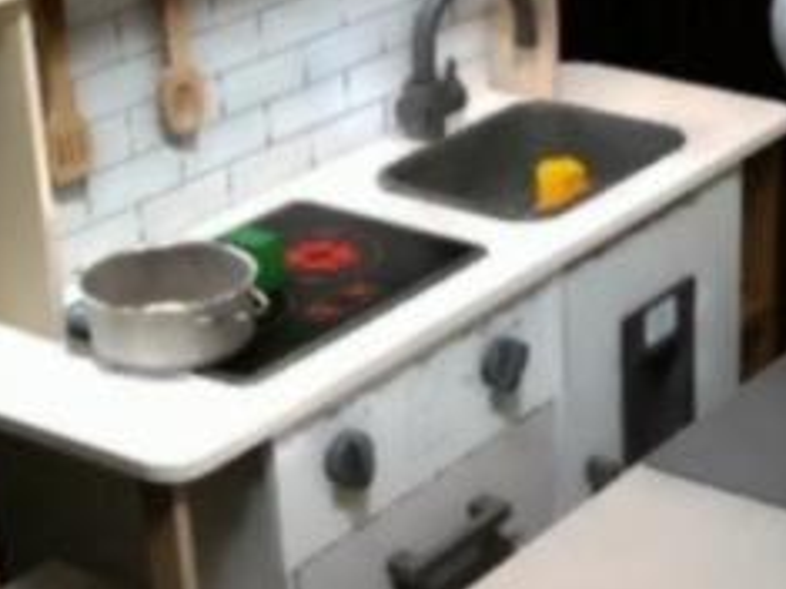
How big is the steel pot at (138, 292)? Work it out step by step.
True size: about 11.2 cm
Opposite edges: (91, 327), (253, 282)
Size in the image = sqrt((253 - 91)^2 + (327 - 282)^2) = 168 px
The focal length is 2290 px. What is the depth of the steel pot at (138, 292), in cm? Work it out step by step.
Depth = focal length * true size / size in the image = 2290 * 11.2 / 168 = 152.7 cm
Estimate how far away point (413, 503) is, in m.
1.680
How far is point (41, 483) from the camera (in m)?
1.677
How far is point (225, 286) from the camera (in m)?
1.627
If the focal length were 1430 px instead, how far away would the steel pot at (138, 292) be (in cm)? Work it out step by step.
Depth = focal length * true size / size in the image = 1430 * 11.2 / 168 = 95.3 cm
